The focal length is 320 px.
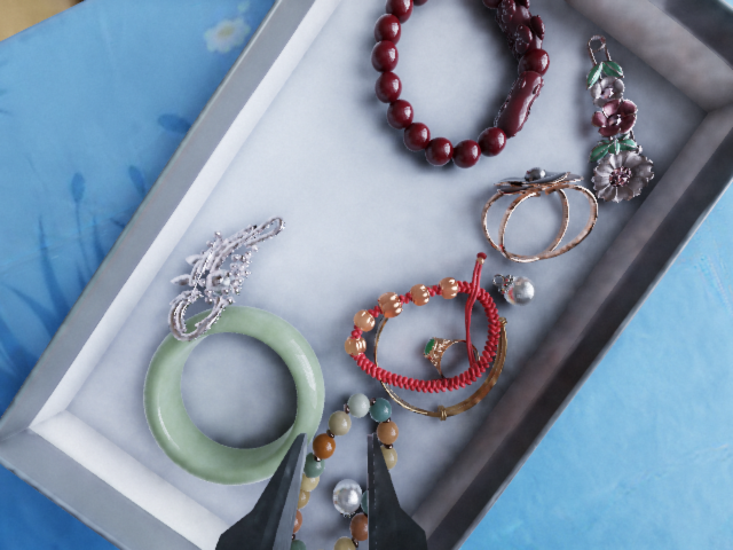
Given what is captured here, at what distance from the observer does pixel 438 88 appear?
0.149m

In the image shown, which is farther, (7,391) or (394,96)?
(7,391)

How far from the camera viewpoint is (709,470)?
0.510ft

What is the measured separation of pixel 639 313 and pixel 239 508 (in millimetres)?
217

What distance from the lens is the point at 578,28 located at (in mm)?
147

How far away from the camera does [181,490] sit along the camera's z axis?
0.159 m

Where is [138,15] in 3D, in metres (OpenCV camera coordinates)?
(-0.108, -0.123, 0.151)

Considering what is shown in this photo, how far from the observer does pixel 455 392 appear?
0.154 metres

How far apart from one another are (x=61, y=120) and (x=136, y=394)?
0.454ft

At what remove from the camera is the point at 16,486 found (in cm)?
16.3

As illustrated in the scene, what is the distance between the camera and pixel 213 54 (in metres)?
0.153

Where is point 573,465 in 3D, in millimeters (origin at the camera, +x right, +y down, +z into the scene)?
(102, 94, 157)

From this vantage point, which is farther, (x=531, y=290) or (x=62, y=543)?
(x=62, y=543)

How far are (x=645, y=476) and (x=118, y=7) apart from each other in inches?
13.37

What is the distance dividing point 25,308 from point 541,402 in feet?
0.809

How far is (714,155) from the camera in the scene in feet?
0.427
